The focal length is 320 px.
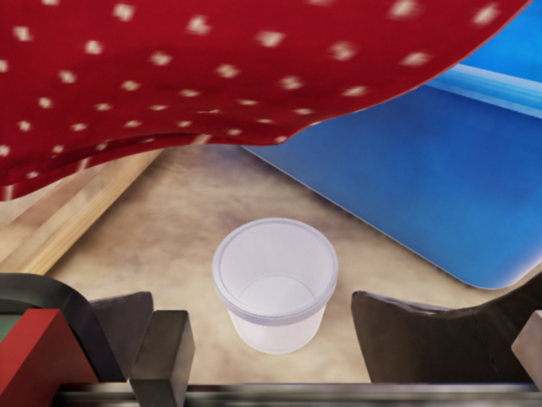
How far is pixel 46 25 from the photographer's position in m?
0.081

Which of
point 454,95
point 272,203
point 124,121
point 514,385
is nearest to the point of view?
point 514,385

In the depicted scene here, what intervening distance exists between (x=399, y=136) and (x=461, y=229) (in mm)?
61

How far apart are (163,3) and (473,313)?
0.312 ft

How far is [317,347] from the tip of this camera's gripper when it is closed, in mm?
63

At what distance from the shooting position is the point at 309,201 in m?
0.268

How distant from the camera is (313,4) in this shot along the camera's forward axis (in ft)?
0.223

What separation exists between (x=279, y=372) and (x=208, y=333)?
46mm

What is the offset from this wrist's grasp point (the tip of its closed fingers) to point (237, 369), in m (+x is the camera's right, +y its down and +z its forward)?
(-0.010, 0.051, 0.026)

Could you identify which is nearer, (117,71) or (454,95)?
(117,71)

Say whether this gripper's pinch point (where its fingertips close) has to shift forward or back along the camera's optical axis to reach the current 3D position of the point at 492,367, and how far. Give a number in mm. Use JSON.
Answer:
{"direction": "back", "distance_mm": 83}

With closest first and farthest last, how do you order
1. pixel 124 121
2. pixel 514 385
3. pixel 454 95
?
pixel 514 385 → pixel 124 121 → pixel 454 95

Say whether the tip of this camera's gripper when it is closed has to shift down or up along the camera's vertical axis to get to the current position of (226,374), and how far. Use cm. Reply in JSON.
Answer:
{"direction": "down", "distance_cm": 5.3}

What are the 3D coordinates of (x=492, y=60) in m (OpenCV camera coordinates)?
(0.239, -0.154, 0.348)

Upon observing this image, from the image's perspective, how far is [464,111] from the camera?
0.454ft

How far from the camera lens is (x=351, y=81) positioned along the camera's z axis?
77mm

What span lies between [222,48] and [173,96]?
23 mm

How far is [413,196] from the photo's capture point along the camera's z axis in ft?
0.618

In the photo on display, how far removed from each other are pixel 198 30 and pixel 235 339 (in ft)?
0.517

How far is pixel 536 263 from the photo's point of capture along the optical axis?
169mm

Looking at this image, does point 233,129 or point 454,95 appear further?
point 454,95

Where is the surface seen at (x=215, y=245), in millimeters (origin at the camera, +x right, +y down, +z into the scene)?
(-40, 31, 235)

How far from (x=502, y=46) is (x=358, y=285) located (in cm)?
31.5

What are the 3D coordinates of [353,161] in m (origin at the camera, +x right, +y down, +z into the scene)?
(0.054, -0.028, 0.211)

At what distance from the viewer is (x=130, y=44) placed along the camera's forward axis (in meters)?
0.081

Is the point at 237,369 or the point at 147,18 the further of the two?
the point at 237,369

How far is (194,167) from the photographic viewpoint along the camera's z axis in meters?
0.312
